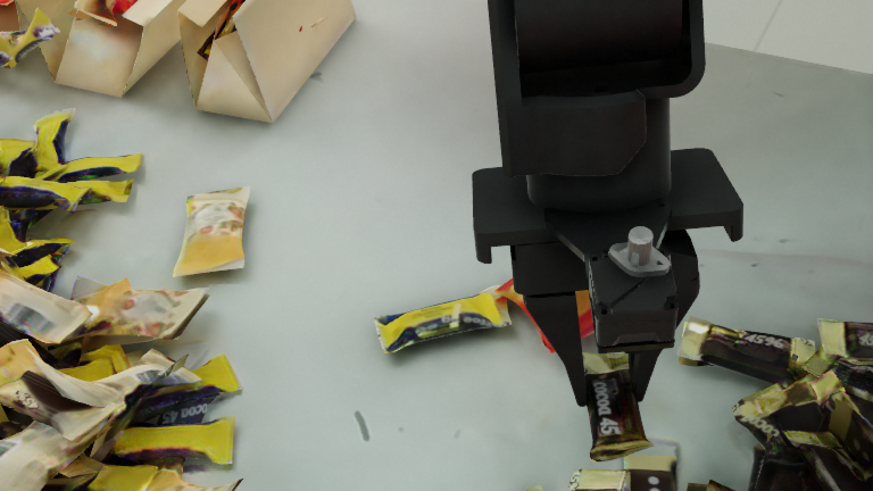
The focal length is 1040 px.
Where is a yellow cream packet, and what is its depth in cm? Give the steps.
Pixel: (221, 226)
Edge pixels: (185, 229), (242, 234)
Size in pixels = sqrt((242 - 185)**2 + (234 - 229)**2) = 57 px
Physical size ~ 3.4 cm
Distance = focal length * physical size / size in pixels = 1040 * 3.4 / 57 = 62.0 cm
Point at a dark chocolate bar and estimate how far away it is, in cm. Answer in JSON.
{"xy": [839, 468], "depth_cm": 42.5}
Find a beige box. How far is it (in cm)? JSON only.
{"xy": [255, 85], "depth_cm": 68.5}
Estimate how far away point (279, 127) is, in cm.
68.9
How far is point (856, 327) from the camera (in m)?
0.51
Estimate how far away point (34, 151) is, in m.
0.68
